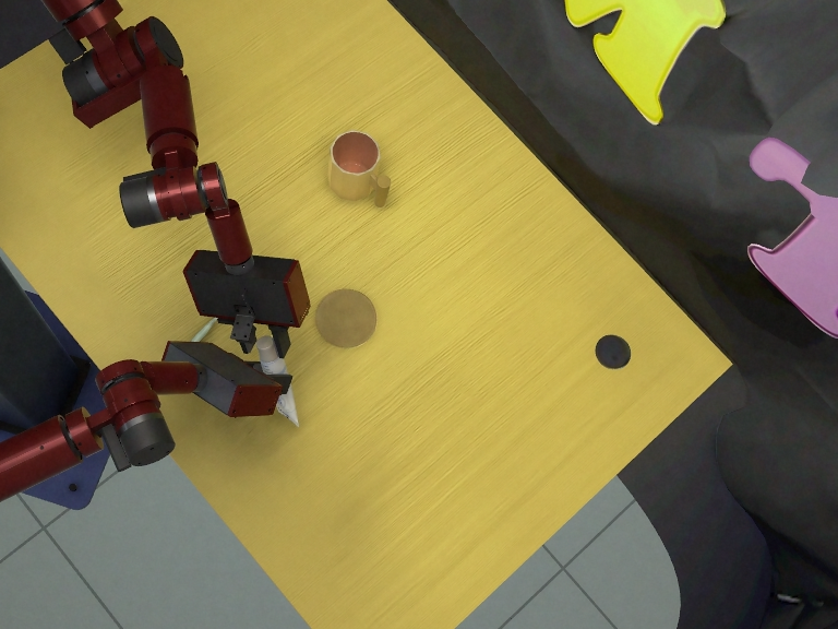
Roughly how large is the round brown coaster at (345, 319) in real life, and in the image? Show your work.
True span: about 9.9 cm
Edges: (315, 318), (377, 318)
Span in pixels = 377 - 315 = 62 px
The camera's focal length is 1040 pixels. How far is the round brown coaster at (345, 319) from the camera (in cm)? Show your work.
Distance = focal length * true span / span in pixels = 1040 * 9.9 / 62 = 166.1 cm
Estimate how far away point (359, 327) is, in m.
1.665
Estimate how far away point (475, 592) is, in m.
1.557
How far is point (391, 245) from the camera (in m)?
1.720
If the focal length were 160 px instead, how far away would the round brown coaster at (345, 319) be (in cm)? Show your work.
Distance = focal length * true span / span in pixels = 160 * 9.9 / 62 = 25.5 cm
